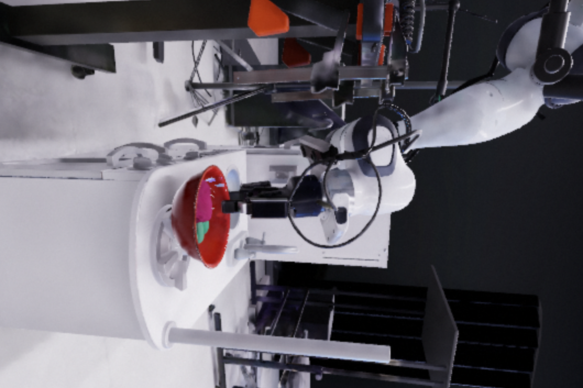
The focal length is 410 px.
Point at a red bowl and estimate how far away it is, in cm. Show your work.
Pixel: (186, 207)
Opposite edges: (200, 171), (200, 262)
Size in the image = 262 - 171 = 91 px
Actual size ≈ 13.1 cm
Distance from the camera = focal length · actual size / size in the image = 410 · 13.1 / 91 = 59.0 cm
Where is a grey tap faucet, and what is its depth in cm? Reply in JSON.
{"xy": [260, 247], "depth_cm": 101.1}
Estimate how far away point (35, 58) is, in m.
0.925
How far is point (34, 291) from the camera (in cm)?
72.7
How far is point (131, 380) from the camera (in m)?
1.406
